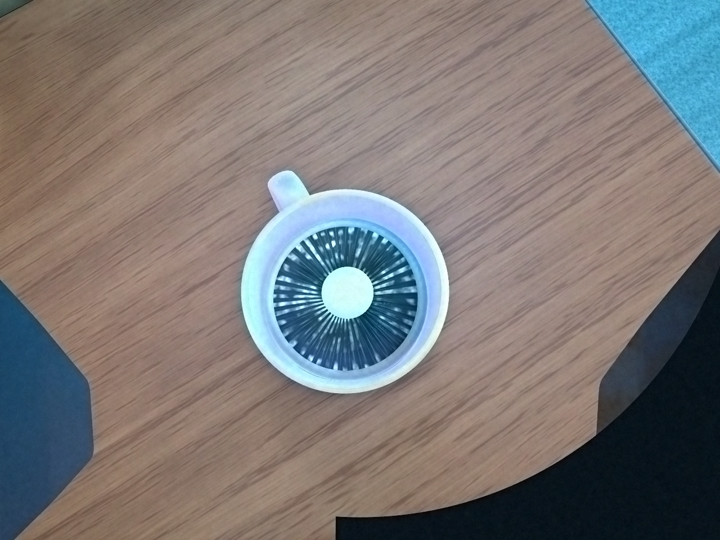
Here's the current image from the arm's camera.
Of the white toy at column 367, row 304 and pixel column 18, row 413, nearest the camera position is pixel column 18, row 413.
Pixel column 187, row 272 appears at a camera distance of 21.9 centimetres.
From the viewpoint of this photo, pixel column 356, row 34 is 23.8 centimetres away.
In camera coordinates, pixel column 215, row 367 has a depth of 21.2 centimetres.
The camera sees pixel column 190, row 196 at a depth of 22.4 centimetres.
